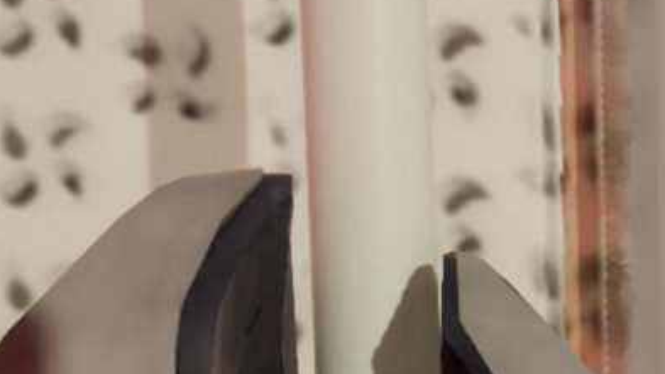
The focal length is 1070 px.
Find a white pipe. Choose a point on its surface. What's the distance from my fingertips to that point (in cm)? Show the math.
Where the fingertips would meet: at (376, 264), depth: about 13.0 cm
White pipe: at (383, 151), depth: about 12.2 cm
Ahead = object depth - fingertip depth = 12.2 - 13.0 = -0.8 cm
Right of the fingertips: about 0.1 cm
Down from the fingertips: about -1.3 cm
Straight-line distance = sqrt(ahead^2 + right^2 + down^2) = sqrt((-0.8)^2 + 0.1^2 + (-1.3)^2) = 1.5 cm
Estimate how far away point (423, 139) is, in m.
0.125
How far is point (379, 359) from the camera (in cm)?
12.2
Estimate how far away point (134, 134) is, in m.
0.189
